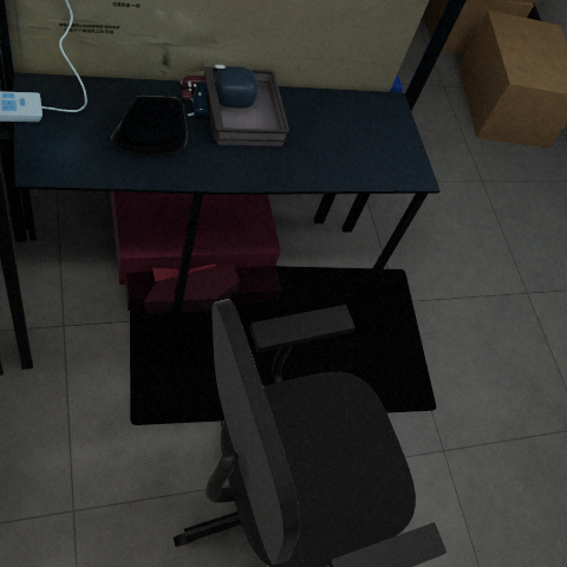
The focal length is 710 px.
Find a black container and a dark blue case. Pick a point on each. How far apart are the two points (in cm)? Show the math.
Black container: at (165, 125), depth: about 179.2 cm
Dark blue case: at (232, 90), depth: about 195.1 cm
Gap across the image: about 19.1 cm
Depth gap = 195.1 - 179.2 = 15.9 cm
Total distance = sqrt(gap across the image^2 + depth gap^2) = sqrt(19.1^2 + 15.9^2) = 24.9 cm
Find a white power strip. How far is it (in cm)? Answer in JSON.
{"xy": [23, 106], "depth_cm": 177.9}
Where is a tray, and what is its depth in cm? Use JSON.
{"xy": [261, 118], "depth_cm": 203.8}
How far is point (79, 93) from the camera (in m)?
1.891
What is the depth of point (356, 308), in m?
2.686
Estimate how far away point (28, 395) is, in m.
2.167
